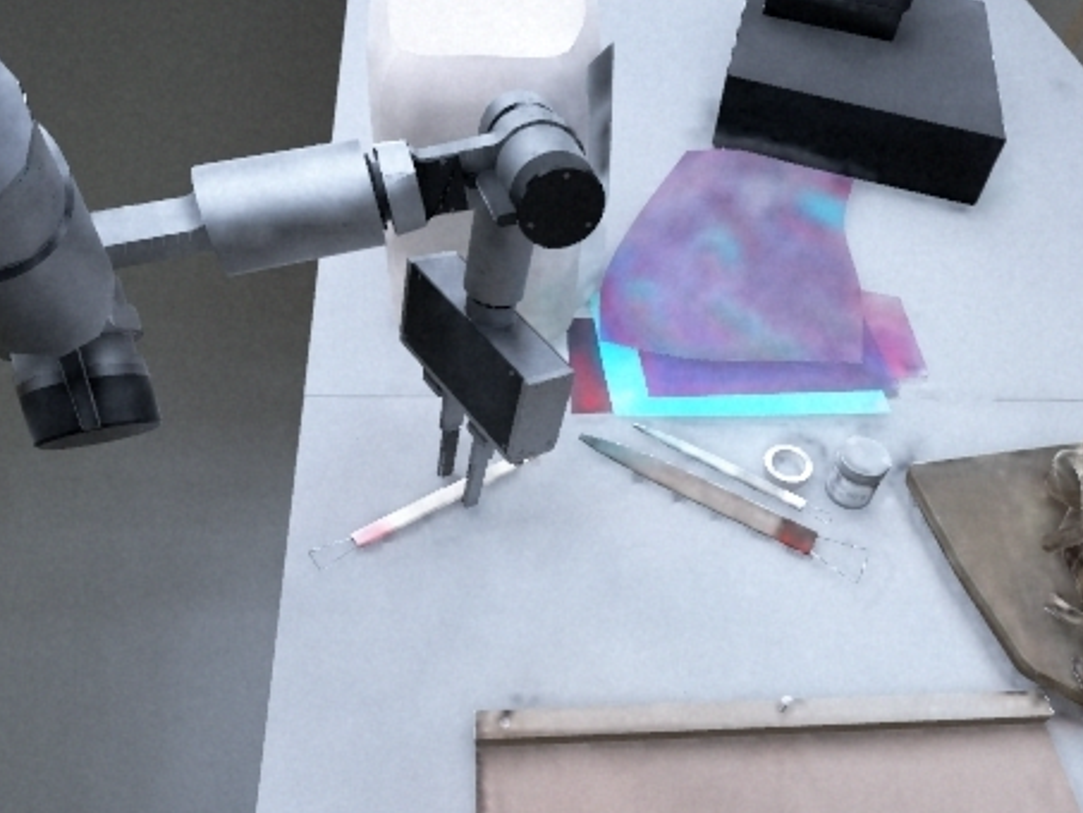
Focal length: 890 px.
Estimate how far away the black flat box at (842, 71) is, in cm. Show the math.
Actual size ~ 35.7 cm
Endpoints: (734, 47), (1001, 108)
Apparent size = sqrt((1001 - 734)**2 + (108 - 47)**2) = 274 px
Depth = focal length * actual size / apparent size = 890 * 35.7 / 274 = 116.0 cm
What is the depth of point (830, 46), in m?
1.205
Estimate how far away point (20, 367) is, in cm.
46.2
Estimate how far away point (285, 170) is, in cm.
48.4
